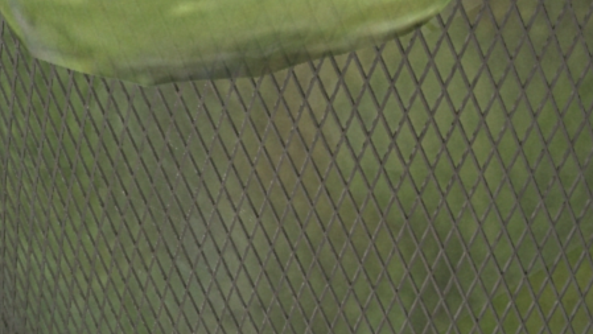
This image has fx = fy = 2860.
Ranking point <330, 169> and point <27, 296> by depth, the farther comes out as point <27, 296>.
The camera is separated from point <46, 230> by forty-five centimetres.
Point <474, 317> lies at roughly forty-three centimetres from the camera.
The distance from the camera to point <285, 277> is forty-three centimetres.
Seen from the camera, point <403, 62> lies at a depth of thirty-eight centimetres.
